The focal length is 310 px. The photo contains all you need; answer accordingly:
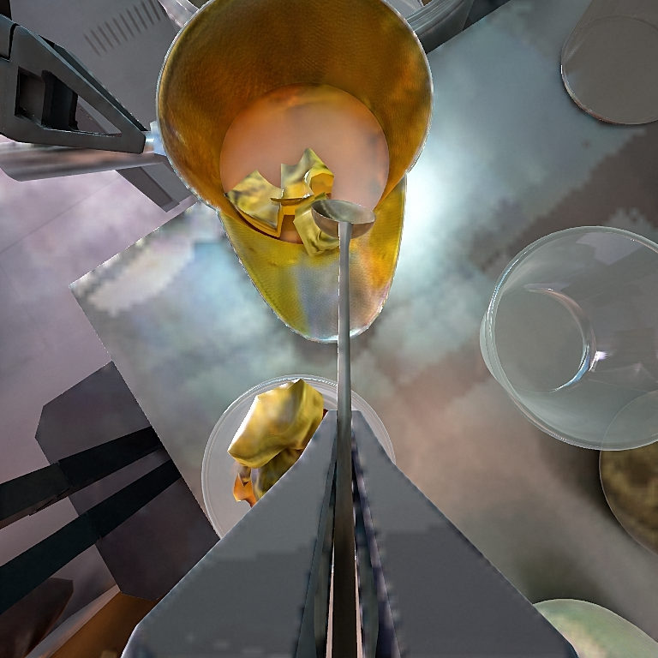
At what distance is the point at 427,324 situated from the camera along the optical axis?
0.308 metres

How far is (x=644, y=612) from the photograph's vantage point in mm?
280

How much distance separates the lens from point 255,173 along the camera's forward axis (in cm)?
28.0

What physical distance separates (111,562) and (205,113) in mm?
1076

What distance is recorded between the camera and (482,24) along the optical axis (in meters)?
0.339

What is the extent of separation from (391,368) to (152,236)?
283 mm

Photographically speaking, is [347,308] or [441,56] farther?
[441,56]

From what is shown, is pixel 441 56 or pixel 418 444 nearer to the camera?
pixel 418 444

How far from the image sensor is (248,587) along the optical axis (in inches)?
1.57

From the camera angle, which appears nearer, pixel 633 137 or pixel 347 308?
pixel 347 308

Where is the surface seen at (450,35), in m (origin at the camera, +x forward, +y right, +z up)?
(0.369, 0.145, 0.352)

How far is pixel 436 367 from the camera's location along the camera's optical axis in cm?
30.4

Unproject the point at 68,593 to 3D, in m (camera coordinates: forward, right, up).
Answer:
(0.801, -0.680, -0.689)

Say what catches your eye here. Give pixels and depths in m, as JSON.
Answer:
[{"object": "long metal ladle", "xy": [340, 218], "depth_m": 0.182}]

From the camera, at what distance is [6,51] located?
7.50 inches

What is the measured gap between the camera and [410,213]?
32.0 centimetres

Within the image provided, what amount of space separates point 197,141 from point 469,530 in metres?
0.442

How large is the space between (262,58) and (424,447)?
1.327ft
